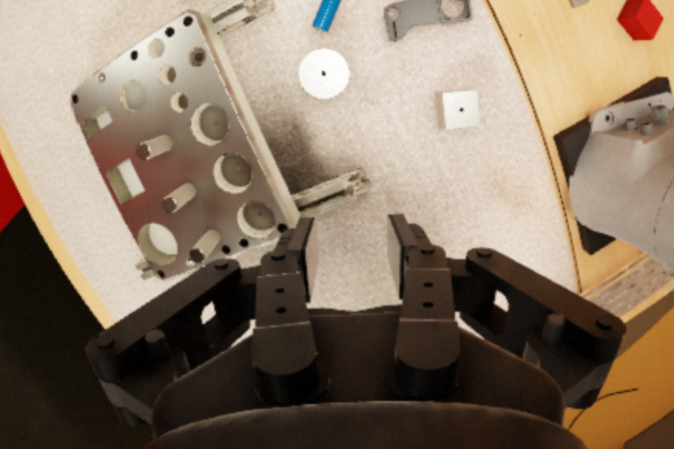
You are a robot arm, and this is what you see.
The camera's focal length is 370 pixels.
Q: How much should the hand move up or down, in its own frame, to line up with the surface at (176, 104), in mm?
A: 55 millimetres up.
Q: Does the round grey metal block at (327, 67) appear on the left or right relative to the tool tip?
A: Left.
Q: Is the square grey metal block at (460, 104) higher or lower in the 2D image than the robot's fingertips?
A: Higher.
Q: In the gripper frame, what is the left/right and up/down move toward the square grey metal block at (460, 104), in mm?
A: 110 millimetres right, 53 millimetres up.
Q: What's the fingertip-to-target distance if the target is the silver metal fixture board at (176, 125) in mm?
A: 247 millimetres.
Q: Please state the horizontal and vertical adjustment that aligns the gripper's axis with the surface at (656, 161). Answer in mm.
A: 302 millimetres right, 20 millimetres up.
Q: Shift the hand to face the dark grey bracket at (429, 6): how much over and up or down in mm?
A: 81 millimetres right, 151 millimetres up.
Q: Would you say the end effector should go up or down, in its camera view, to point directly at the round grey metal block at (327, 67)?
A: Up.
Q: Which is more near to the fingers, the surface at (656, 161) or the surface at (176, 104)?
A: The surface at (176, 104).
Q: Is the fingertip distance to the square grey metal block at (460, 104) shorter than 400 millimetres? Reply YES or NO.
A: YES.
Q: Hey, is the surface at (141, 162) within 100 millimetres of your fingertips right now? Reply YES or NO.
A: NO.
